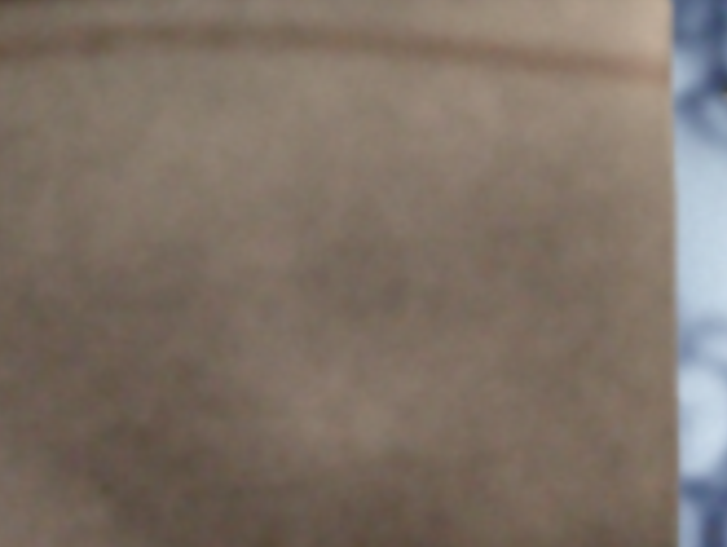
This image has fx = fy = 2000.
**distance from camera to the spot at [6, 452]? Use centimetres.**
It's about 15.0 cm away.

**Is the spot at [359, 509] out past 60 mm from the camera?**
Yes.

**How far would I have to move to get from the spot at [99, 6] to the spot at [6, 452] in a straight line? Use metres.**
roughly 0.034 m

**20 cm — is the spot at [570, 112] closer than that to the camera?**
Yes.

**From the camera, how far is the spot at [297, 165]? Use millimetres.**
That's 150 mm.

